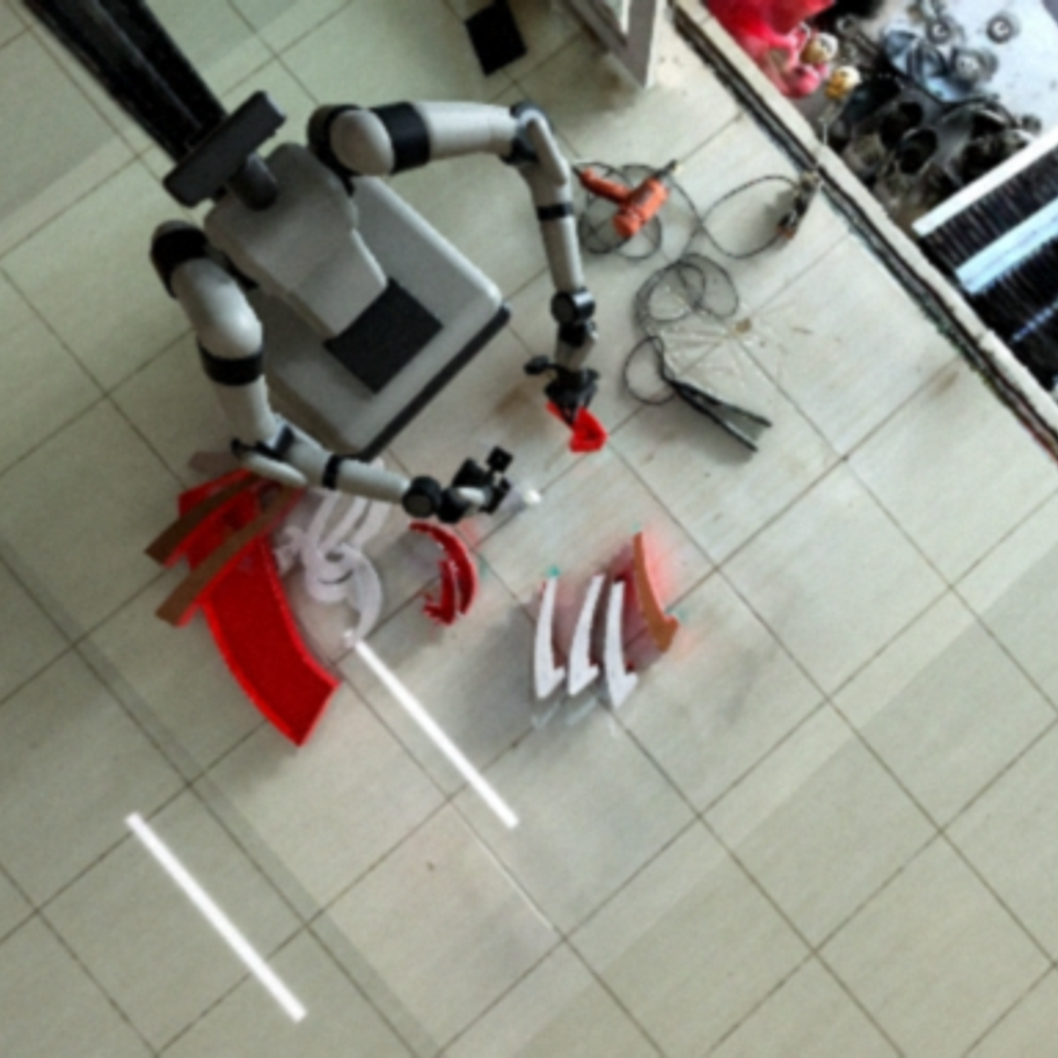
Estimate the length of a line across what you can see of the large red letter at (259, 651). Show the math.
Real size: about 16.8 cm
Edges: (229, 666), (297, 633)
Size in the image = sqrt((297 - 229)^2 + (666 - 633)^2) = 76 px
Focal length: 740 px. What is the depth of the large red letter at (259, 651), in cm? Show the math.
Depth = focal length * real size / size in the image = 740 * 16.8 / 76 = 163.6 cm
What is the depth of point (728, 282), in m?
1.759
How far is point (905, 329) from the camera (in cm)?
177.6
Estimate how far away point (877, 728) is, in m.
1.699
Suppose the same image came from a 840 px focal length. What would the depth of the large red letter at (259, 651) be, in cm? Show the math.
Depth = focal length * real size / size in the image = 840 * 16.8 / 76 = 185.7 cm
